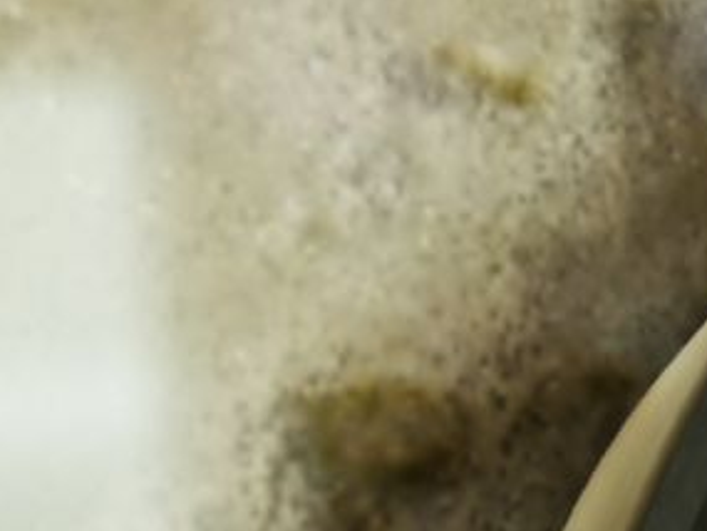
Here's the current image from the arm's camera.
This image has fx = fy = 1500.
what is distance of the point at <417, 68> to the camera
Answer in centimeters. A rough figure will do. approx. 12 centimeters
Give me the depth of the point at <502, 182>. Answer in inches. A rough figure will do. approx. 5 inches
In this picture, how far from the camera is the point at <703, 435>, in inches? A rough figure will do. approx. 3 inches
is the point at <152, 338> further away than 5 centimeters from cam yep
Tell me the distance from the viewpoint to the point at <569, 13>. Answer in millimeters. approx. 122 millimeters
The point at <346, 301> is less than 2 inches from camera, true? nope
